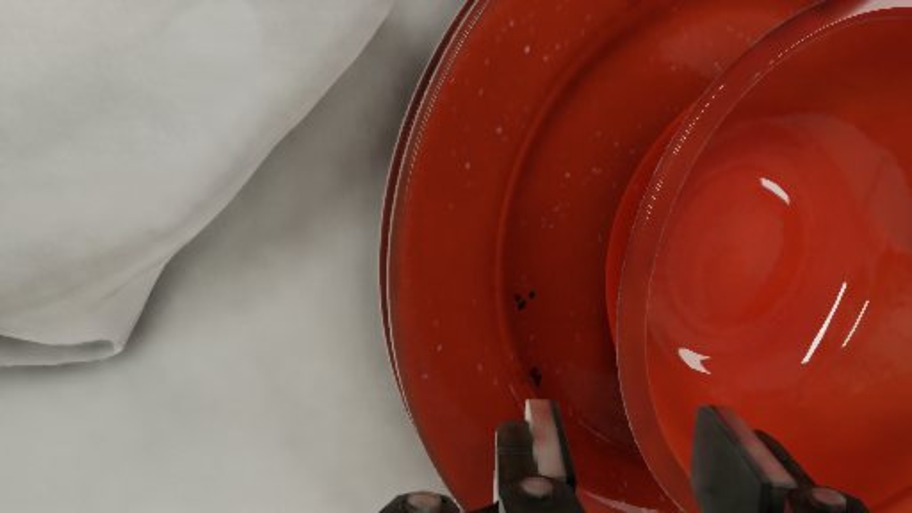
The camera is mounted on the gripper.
Test item: indicate whether the point at <813, 389> is located left or right of the gripper. Should be right.
Is the closest approach of the TCP's axis to the point at <533, 382> within 0.04 m? (yes/no) Yes
For this frame, decide whether the end effector is aligned with the point at <875, 414> to within 0.05 m. (yes/no) No
What distance along the pointing axis separates the jaws from the point at <533, 382>? Around 0.085 m forward.
